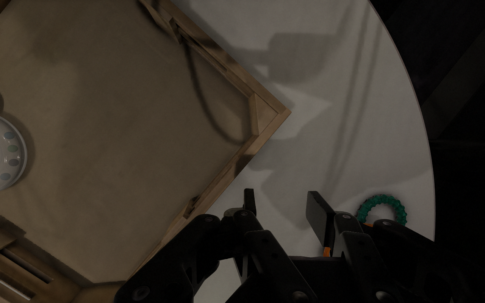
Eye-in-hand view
Input: Exercise: find the lateral displacement from the fingertips to the teal green ring @ <400, 218>. Answer in inches.
Output: Right: 6.5 inches.
Input: Q: in the tool frame, how should the end effector translate to align with the spot at pixel <18, 85> (inches)?
Output: Left: 10.0 inches / up: 3.4 inches.
Input: Measure how far the spot at pixel <238, 13> is from the gripper's fingertips. Answer in inches.
Output: 8.0 inches.
Input: can u tell if the spot at pixel <340, 74> is left or right of gripper
Output: Right.
Input: On the wrist camera, does the arm need to shift up or down to be pointed dead at the teal green ring @ <400, 218>?
Output: Down.
Input: How far ahead along the tool axis is the teal green ring @ <400, 218> from the TCP (inches)?
Output: 3.7 inches.
Input: Should the arm shift up or down, in the image from its camera, to be aimed at the spot at pixel <340, 74>?
Output: Up.
